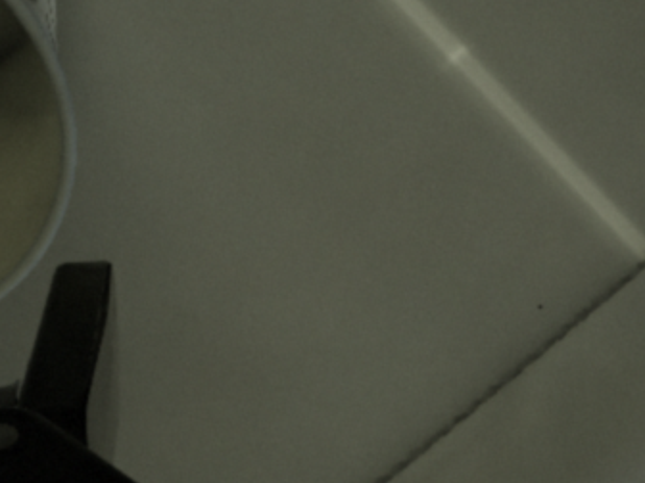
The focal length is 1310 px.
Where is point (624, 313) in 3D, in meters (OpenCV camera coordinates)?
(0.088, 0.021, 0.392)

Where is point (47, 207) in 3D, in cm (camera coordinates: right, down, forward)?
(-5.1, -0.6, 24.0)

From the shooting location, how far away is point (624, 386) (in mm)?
401

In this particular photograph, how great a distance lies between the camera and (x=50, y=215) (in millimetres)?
238

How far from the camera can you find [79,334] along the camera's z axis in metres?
0.137

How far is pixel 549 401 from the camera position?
15.89 inches

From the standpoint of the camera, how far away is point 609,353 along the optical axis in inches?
15.62

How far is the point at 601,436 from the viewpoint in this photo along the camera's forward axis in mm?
408

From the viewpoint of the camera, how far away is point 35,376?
0.129 metres

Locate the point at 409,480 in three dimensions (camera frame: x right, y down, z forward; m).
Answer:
(0.028, 0.076, 0.416)

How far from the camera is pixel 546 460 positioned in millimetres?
412

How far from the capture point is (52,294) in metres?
0.147
